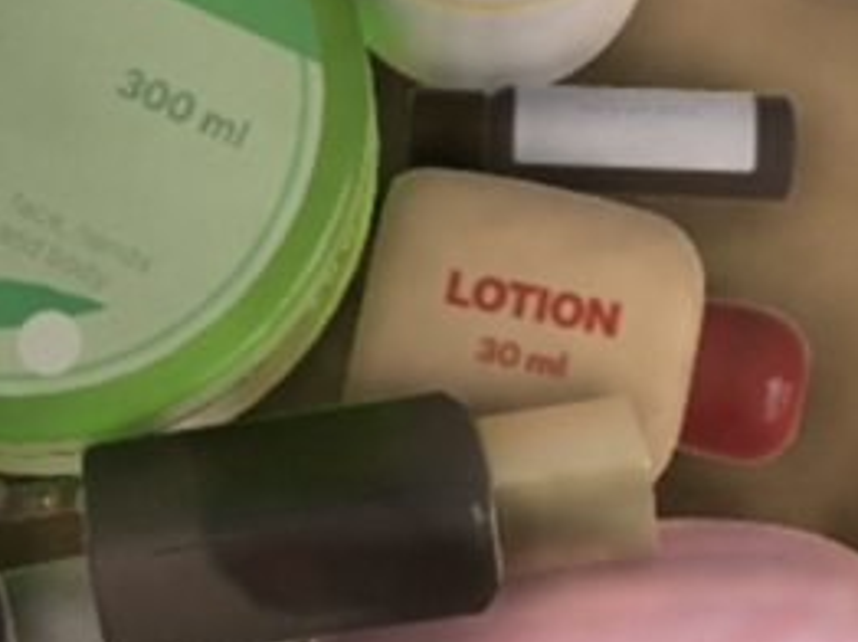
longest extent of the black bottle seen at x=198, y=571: 55 mm
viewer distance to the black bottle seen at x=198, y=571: 399 mm
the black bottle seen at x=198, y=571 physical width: 32 mm
